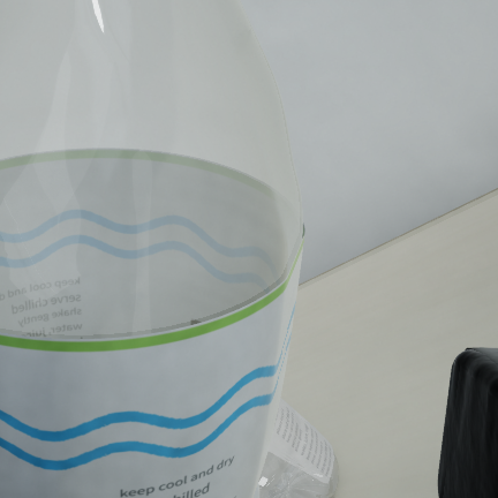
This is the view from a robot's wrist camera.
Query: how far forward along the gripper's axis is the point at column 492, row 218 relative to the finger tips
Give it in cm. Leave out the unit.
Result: 39.0
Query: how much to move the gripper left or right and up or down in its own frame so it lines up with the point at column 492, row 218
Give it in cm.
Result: right: 19.8; down: 9.0
